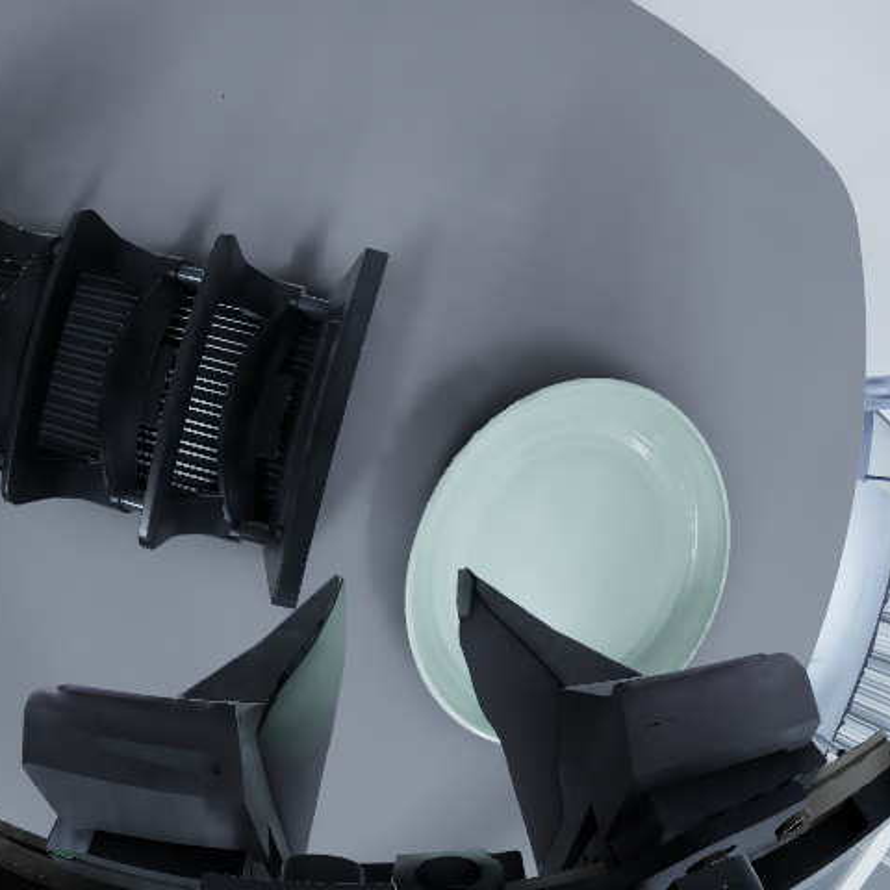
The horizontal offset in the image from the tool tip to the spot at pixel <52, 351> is 12.0cm left.
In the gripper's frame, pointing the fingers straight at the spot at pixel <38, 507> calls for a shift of 17.8cm left and 1.2cm down.
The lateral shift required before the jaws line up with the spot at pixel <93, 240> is 10.9cm left.
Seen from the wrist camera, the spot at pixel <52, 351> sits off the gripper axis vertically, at 6.5cm up.
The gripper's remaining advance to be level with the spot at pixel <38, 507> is 7.9cm.
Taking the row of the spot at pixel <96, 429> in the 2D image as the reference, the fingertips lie below it.
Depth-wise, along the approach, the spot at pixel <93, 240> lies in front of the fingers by 5.5cm.
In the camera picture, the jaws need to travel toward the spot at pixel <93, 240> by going up.
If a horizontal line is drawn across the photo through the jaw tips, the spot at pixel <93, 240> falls above it.
